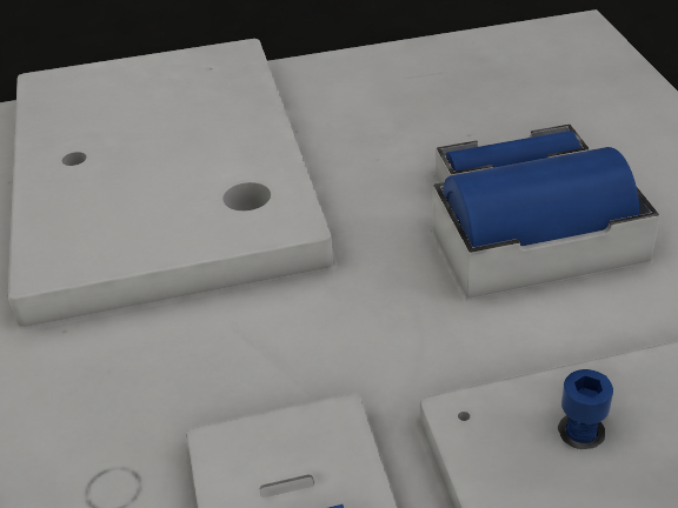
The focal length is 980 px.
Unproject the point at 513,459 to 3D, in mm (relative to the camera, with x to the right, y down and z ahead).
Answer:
(46, 54, 258)

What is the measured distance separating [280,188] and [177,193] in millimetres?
37

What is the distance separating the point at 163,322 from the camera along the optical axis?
1.048 ft

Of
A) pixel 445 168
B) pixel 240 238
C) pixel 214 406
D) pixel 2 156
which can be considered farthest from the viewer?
pixel 2 156

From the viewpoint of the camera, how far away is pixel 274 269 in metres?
0.33

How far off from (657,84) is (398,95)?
0.11m

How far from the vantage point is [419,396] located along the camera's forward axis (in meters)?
0.29

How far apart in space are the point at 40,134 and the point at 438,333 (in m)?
0.18

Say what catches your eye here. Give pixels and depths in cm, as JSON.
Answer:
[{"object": "small blue fastener", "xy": [592, 390], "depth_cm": 25.7}, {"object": "large blue cylinder", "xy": [509, 213], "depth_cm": 30.9}]

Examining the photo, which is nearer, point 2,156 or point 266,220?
point 266,220

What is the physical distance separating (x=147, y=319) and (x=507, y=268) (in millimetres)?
118

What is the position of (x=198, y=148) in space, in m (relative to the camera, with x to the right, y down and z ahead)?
(-0.053, -0.040, 0.373)

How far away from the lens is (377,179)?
37.5 cm

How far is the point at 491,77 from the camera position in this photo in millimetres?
429

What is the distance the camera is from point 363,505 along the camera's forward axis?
9.85 inches

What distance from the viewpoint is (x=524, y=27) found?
0.46 m

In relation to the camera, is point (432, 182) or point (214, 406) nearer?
point (214, 406)

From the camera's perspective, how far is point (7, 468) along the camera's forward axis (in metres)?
0.28
